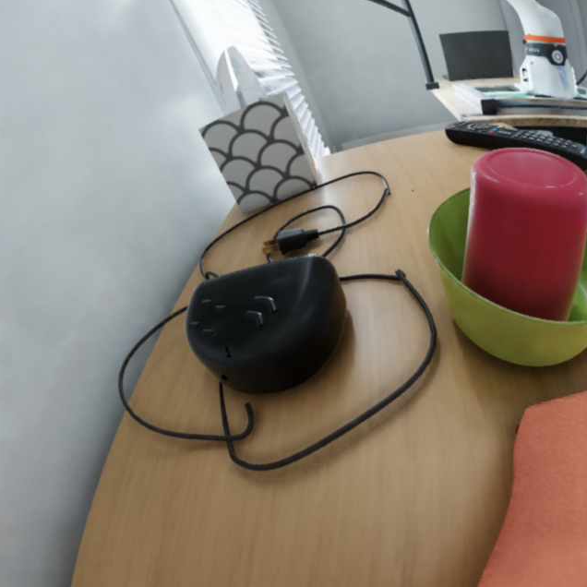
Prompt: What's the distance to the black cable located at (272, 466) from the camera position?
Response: ~115 millimetres

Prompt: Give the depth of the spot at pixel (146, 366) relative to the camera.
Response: ~217 millimetres

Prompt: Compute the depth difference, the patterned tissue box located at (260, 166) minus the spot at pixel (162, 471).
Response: ~193 millimetres

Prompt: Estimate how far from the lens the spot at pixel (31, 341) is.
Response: ~162 millimetres

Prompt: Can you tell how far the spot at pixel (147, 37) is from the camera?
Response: ~298 millimetres

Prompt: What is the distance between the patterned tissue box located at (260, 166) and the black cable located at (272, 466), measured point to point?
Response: ~322 millimetres

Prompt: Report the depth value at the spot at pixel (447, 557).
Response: ~66 millimetres

